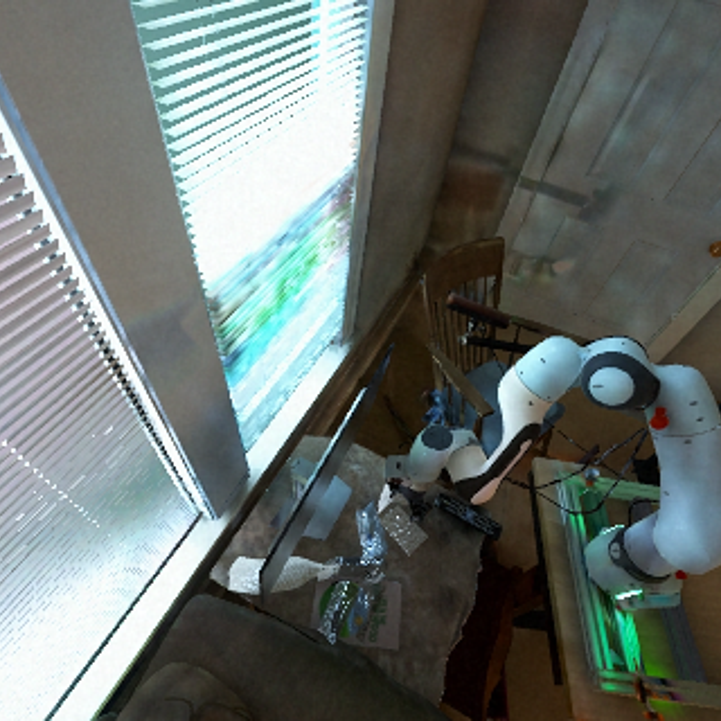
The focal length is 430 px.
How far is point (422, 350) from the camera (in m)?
2.466
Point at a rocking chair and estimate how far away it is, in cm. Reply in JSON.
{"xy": [444, 273], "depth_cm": 160.9}
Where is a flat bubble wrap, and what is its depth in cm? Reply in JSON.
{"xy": [399, 519], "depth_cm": 126.8}
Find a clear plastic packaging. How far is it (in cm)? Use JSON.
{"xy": [348, 568], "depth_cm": 112.6}
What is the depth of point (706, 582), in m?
1.118
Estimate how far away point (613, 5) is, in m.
1.553
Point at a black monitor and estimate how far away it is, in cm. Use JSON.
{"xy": [305, 474], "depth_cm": 110.0}
